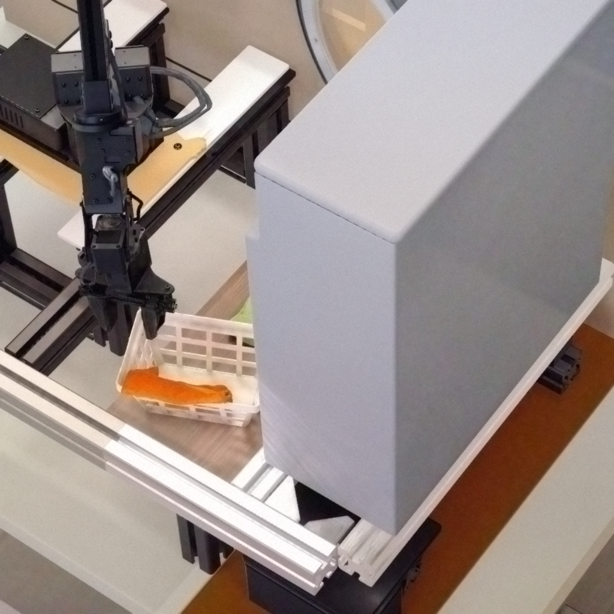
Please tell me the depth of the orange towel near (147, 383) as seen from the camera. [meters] 2.06 m.
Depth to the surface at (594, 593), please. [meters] 1.75 m.
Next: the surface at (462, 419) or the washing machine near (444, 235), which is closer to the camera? The washing machine near (444, 235).
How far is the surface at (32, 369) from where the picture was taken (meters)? 2.13 m.
